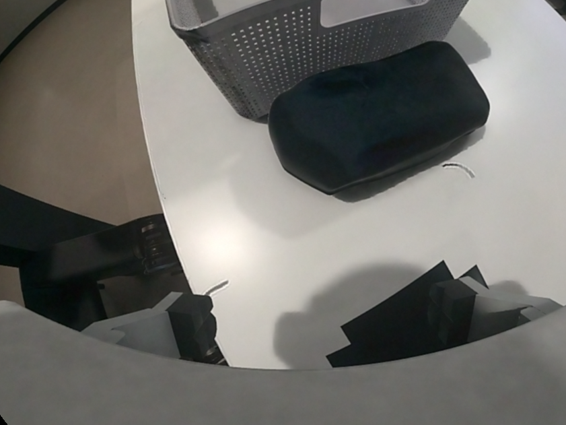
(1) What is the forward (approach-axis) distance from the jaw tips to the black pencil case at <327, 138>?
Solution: 8.9 cm.
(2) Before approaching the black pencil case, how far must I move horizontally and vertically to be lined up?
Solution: Right: 0.6 cm, then up: 7.0 cm.
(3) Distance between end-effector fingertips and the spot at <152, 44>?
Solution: 37.8 cm.
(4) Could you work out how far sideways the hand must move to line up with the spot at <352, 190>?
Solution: Right: 3.0 cm.
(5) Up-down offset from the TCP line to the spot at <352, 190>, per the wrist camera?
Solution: Up: 3.3 cm.
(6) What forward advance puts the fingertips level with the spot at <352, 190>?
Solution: 13.8 cm.
